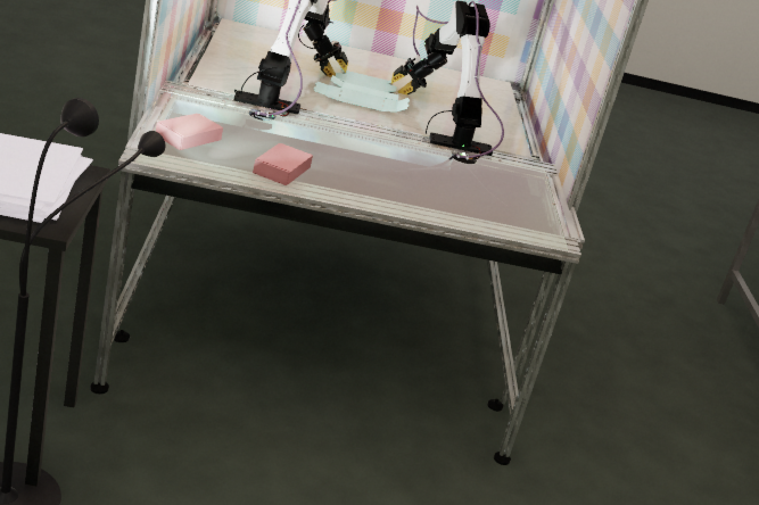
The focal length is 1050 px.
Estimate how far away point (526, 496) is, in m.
3.079
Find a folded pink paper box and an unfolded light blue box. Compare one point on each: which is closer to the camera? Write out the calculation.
Folded pink paper box: pixel (290, 165), depth ≈ 280.4 cm
Unfolded light blue box: pixel (365, 96), depth ≈ 351.4 cm
Depths: 280.4 < 351.4
Closer: folded pink paper box
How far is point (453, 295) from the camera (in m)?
4.012
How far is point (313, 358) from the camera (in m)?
3.430
